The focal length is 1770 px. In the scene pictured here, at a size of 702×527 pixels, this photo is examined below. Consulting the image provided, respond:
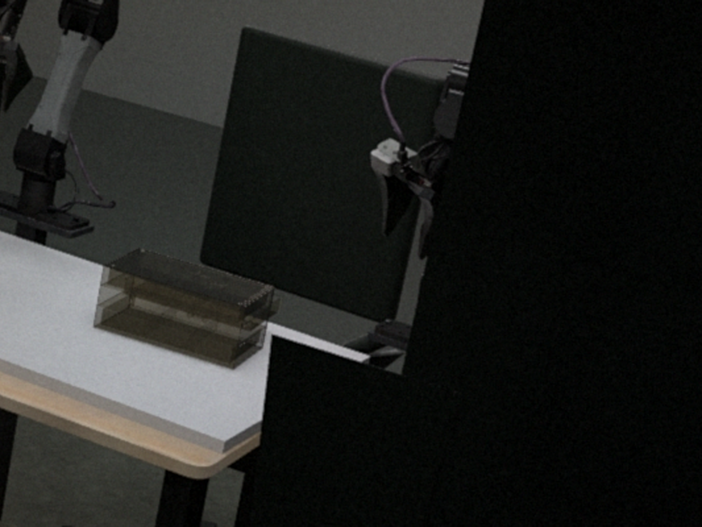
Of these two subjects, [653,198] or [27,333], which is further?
[27,333]

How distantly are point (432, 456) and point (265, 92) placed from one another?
1820 mm

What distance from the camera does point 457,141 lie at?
1704 mm

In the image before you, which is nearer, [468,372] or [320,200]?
[468,372]

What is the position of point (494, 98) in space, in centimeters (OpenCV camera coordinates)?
(13.7, -15.7, 168.3)

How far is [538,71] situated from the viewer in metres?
1.663

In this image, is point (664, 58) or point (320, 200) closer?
point (664, 58)

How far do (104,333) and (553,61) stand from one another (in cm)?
126.8

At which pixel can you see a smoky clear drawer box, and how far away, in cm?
(203, 314), 269.4 cm

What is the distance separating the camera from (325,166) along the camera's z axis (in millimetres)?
3472

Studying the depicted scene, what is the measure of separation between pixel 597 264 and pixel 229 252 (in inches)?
76.98

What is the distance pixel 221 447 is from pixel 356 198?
1.104 m

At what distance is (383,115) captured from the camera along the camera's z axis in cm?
340.3

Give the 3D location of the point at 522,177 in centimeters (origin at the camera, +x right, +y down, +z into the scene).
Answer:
(16.3, -8.2, 168.7)

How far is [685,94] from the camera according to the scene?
1652 mm

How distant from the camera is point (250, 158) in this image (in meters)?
3.536

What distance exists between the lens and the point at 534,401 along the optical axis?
1.733 m

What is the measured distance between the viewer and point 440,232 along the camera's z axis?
172.8cm
